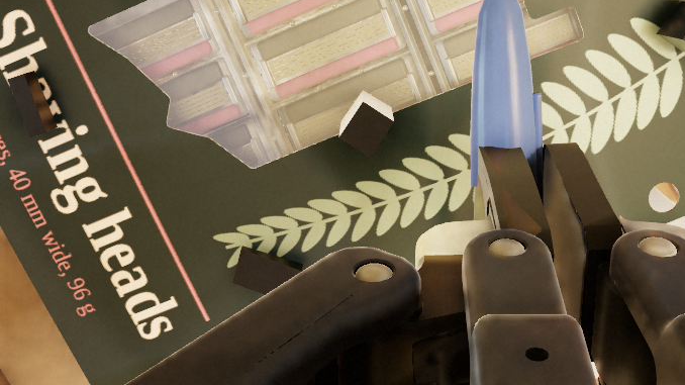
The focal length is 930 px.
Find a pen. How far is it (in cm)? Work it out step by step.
Pixel: (502, 102)
Edge pixels: (472, 100), (541, 99)
Apparent size = √((541 - 472)² + (100 - 99)²) = 69 px
True size ≈ 1.2 cm
Depth = focal length × true size / apparent size = 930 × 1.2 / 69 = 16.2 cm
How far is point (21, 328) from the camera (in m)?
0.326
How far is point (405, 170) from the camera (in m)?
0.254
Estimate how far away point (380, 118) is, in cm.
22.9
